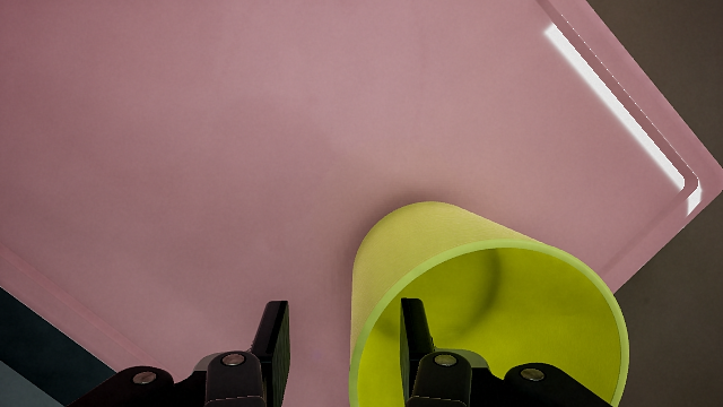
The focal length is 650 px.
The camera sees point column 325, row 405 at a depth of twenty-six centimetres.
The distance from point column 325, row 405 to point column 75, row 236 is eleven centimetres.
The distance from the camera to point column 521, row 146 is twenty-four centimetres.
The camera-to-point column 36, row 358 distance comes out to one hundred thirteen centimetres.
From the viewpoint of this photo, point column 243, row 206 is twenty-four centimetres away.
